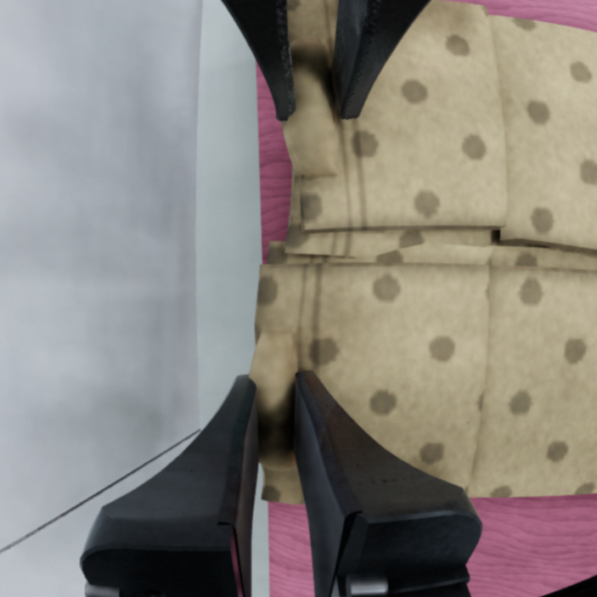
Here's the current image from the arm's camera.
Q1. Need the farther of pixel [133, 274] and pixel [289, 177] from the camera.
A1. Probably pixel [133, 274].

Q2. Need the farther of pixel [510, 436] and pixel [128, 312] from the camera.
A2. Probably pixel [128, 312].

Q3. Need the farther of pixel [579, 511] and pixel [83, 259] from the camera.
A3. Probably pixel [83, 259].

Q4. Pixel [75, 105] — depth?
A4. Its depth is about 19.7 centimetres.

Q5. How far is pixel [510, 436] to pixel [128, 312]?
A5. 24.3 centimetres

